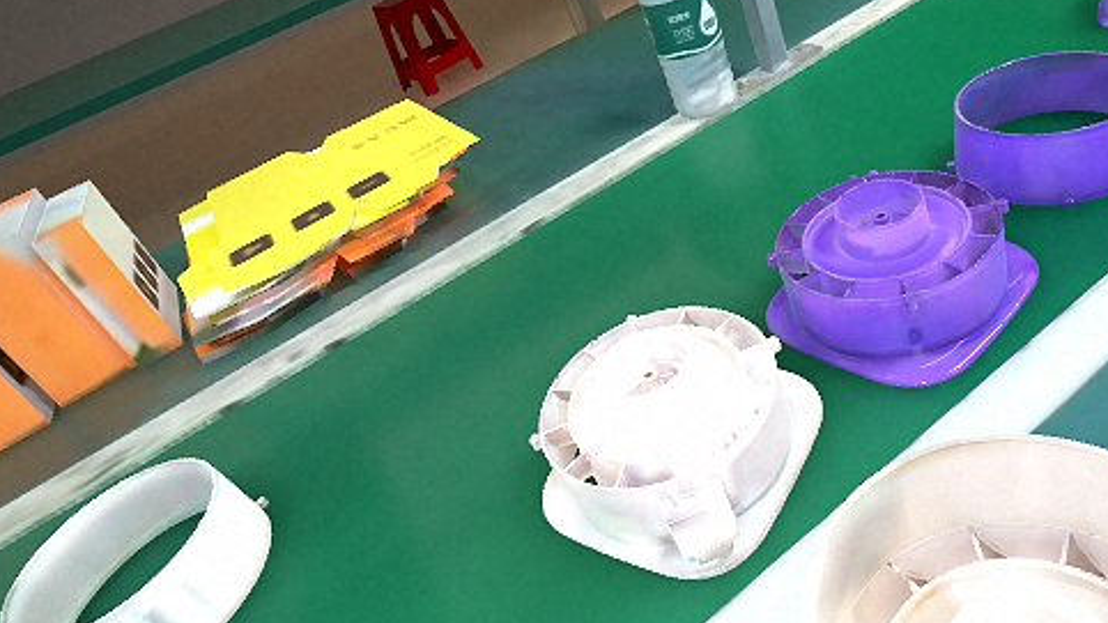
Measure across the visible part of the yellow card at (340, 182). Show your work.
Real span: about 25.3 cm
Edges: (209, 251), (452, 124)
Apparent span = sqrt((452 - 209)^2 + (251 - 124)^2) = 274 px
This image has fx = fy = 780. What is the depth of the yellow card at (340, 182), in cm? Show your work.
Depth = focal length * real span / apparent span = 780 * 25.3 / 274 = 72.0 cm
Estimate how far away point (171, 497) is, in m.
0.498
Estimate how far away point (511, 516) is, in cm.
42.3
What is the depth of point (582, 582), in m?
0.373
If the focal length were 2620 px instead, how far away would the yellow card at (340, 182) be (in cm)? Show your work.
Depth = focal length * real span / apparent span = 2620 * 25.3 / 274 = 241.9 cm
